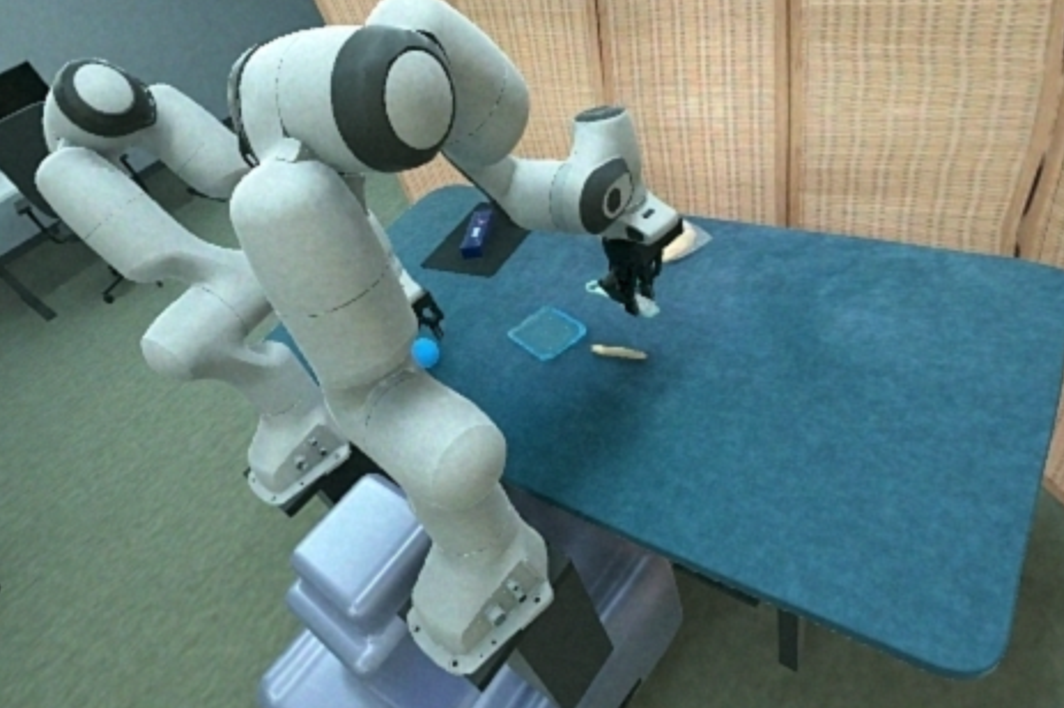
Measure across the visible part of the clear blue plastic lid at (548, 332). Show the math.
Real span ≈ 11.5 cm
Opposite edges: (525, 349), (570, 317)
Span in pixels = √((570 - 525)² + (349 - 317)²) = 55 px
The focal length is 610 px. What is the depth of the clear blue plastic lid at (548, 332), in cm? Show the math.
Distance from the camera = focal length × real span / span in pixels = 610 × 11.5 / 55 = 127.5 cm
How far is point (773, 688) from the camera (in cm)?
131.2
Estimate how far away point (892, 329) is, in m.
0.991
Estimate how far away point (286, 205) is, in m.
0.454
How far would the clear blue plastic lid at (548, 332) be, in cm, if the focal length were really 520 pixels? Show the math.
Distance from the camera = focal length × real span / span in pixels = 520 × 11.5 / 55 = 108.7 cm
